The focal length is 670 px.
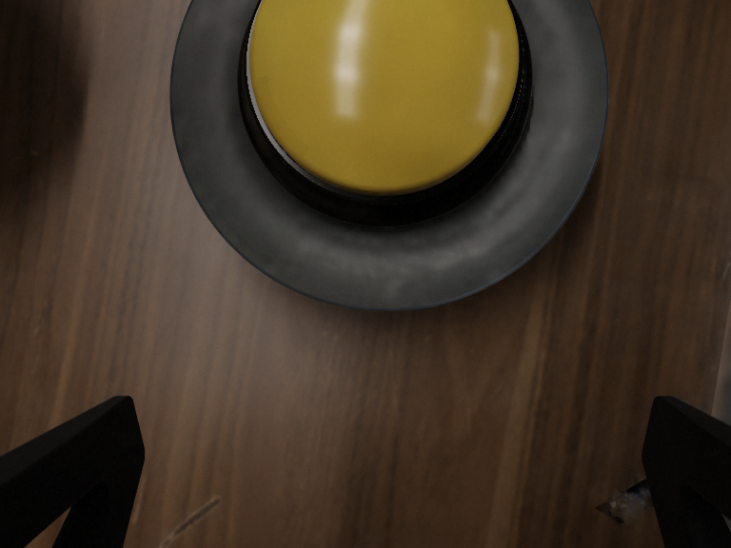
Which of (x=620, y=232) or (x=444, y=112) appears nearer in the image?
(x=444, y=112)

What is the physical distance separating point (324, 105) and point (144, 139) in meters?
0.117

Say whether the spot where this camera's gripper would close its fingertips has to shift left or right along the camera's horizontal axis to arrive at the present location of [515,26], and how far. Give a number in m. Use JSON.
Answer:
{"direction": "right", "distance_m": 0.036}

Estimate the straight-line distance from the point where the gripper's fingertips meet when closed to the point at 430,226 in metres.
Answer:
0.101

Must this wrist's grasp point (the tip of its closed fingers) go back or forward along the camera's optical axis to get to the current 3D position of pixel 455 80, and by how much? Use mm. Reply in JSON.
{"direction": "forward", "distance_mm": 55}

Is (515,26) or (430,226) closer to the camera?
(515,26)

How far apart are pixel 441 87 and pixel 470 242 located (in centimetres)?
5.4

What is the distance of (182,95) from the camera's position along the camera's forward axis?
0.694 ft

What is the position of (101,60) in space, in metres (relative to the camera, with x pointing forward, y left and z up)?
(0.263, 0.104, 0.084)

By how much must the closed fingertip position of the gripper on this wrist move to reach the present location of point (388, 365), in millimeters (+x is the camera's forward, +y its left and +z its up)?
(140, -5, -9)

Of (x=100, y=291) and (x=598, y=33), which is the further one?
(x=100, y=291)

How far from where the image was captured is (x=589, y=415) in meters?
0.253

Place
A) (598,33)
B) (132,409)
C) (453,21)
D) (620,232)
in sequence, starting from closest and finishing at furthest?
(132,409) < (453,21) < (598,33) < (620,232)

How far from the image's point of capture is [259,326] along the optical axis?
0.850ft

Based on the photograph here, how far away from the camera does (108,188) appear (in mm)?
262

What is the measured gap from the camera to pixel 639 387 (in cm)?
25.3

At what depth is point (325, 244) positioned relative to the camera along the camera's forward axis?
20.9cm

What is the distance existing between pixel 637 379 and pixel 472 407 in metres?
0.063

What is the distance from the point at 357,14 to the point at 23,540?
0.456 feet

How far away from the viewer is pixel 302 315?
25.8cm

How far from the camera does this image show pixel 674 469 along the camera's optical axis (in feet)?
0.341

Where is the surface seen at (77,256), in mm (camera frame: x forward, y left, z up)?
(262, 113, 7)

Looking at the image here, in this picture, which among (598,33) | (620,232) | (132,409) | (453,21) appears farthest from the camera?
(620,232)

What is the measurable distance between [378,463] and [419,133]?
13.7cm

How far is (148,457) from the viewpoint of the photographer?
0.854 ft

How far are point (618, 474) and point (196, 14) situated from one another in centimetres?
22.1

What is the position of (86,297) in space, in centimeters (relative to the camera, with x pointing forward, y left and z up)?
(26.2, 10.9, -0.9)
